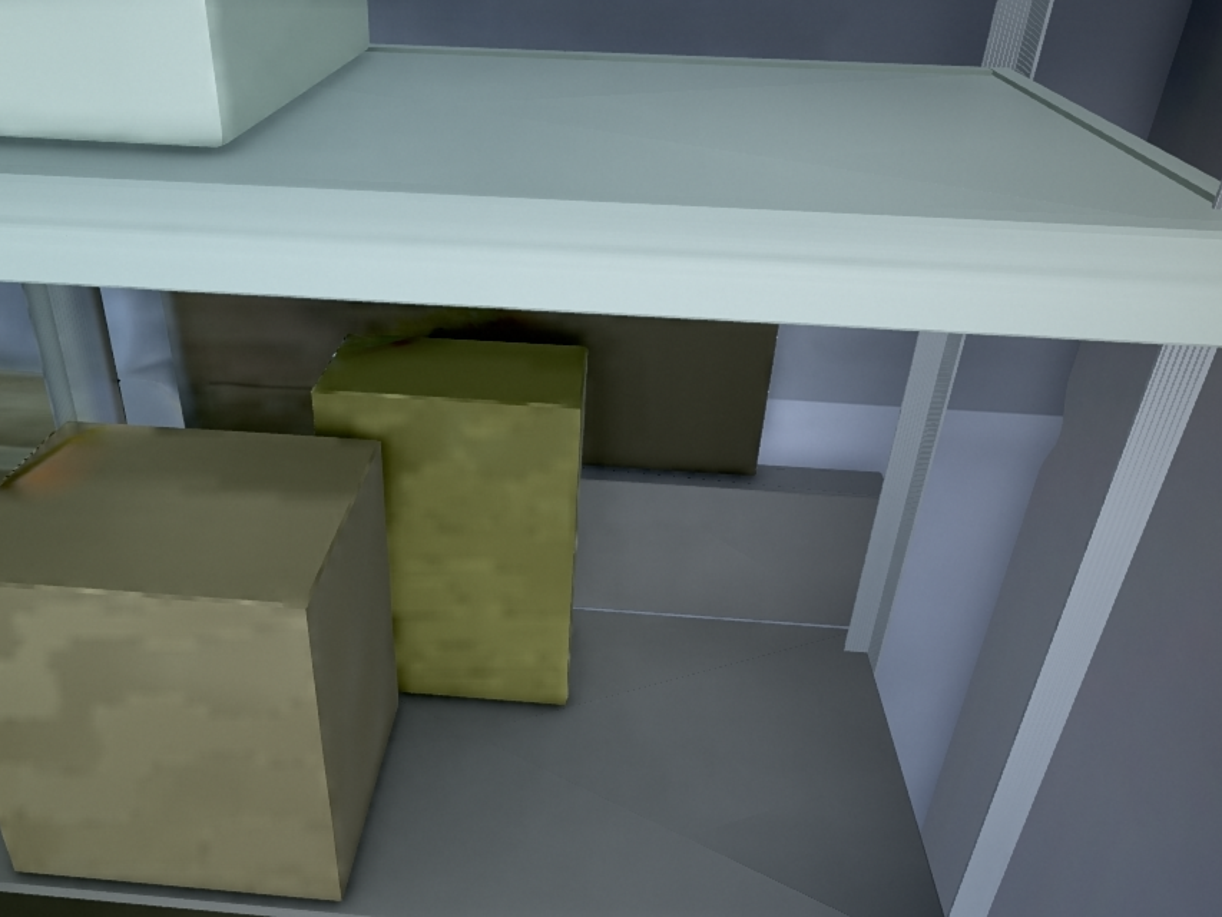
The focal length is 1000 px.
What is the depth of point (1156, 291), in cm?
47.6
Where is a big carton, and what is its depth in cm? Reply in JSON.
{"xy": [199, 722], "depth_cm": 77.7}
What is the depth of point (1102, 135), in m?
0.64
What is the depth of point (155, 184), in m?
0.49
